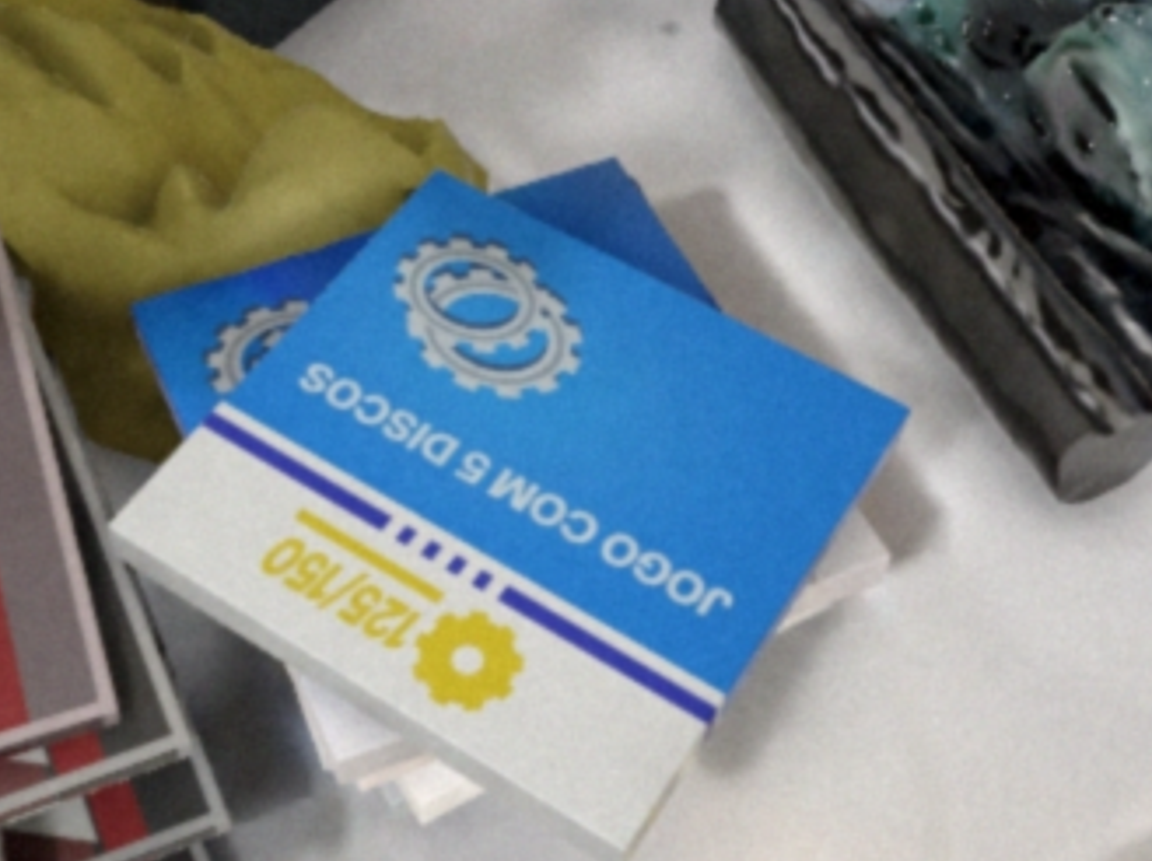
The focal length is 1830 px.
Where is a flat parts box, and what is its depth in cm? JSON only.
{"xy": [621, 495], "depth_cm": 39.1}
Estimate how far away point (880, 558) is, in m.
0.396
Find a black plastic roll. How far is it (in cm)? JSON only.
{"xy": [936, 180], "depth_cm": 51.2}
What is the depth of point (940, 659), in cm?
46.6
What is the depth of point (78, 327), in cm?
45.9
